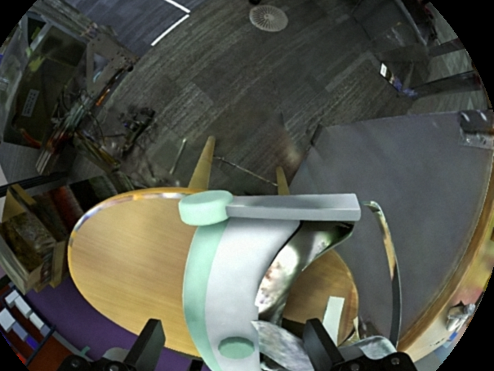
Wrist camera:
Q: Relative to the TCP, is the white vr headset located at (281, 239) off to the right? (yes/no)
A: Yes.
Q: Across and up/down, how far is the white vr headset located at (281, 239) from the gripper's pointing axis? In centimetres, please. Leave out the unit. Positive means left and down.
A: (-2.7, -5.4)
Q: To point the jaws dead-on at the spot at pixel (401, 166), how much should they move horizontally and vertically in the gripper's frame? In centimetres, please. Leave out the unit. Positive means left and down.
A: (-32.7, -11.8)
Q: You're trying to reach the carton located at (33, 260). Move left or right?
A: left
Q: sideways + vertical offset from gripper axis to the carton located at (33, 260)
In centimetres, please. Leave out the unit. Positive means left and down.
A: (42.3, 7.4)
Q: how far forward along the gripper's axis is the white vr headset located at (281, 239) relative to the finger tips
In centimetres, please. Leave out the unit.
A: 0.8
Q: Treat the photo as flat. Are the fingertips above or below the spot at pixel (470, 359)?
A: Above.
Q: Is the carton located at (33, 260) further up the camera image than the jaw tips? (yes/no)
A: Yes.
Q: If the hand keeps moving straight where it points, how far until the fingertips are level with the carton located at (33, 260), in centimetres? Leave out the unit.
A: 11.2
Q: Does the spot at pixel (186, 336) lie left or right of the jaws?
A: left
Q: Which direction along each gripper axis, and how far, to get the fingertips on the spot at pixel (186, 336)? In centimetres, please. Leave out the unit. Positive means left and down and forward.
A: (7.3, 15.3, 11.7)
